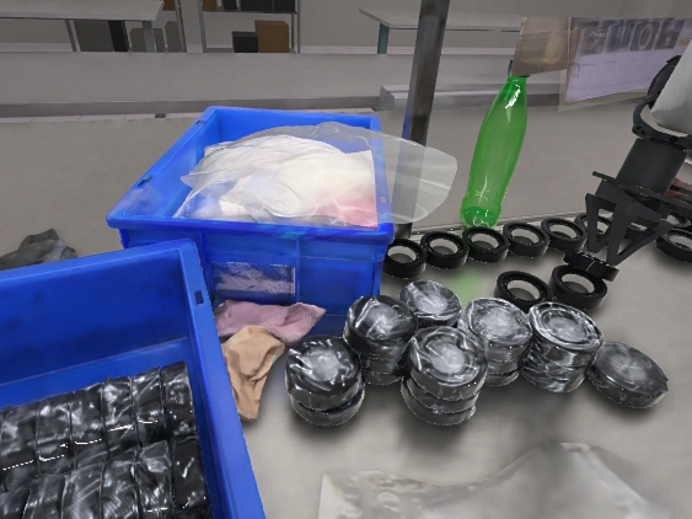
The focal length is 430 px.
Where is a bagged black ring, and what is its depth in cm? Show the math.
Location: (317, 381)
Opposite edges: (285, 372), (361, 372)
Size in the image = 361 − 285 = 76 px
Physical size ≈ 7.4 cm
Distance from the camera = focal length × physical size / size in the image = 430 × 7.4 / 76 = 41.9 cm
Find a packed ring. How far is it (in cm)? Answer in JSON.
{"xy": [117, 428], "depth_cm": 33.5}
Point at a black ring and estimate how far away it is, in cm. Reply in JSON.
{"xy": [609, 269], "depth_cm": 59.3}
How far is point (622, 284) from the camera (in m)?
0.636
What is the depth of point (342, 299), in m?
0.533
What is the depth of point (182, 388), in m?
0.360
